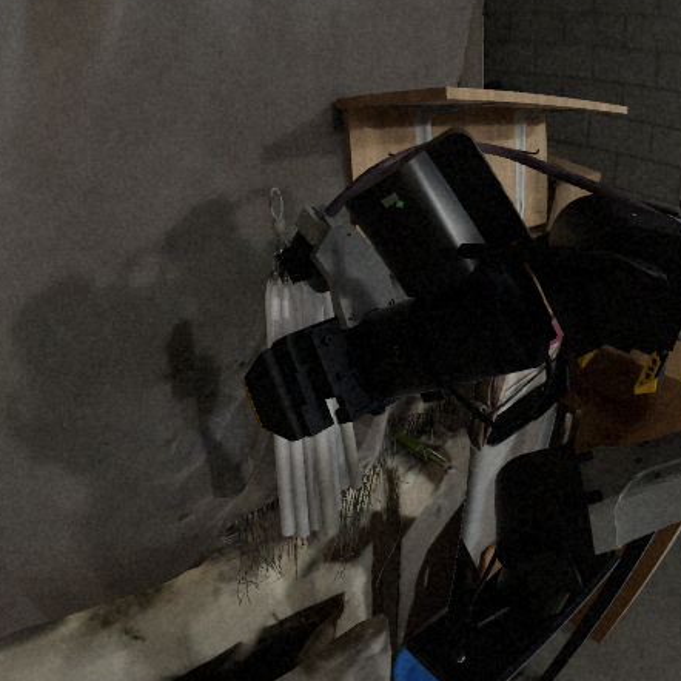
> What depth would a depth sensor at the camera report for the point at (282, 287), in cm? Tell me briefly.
Close to 34.4 cm.
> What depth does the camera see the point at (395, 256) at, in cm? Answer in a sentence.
It's about 23.0 cm away.
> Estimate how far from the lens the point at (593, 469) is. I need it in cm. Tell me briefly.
About 29.8 cm.
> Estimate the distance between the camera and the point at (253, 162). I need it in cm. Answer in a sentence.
The point at (253, 162) sits about 42.7 cm away.
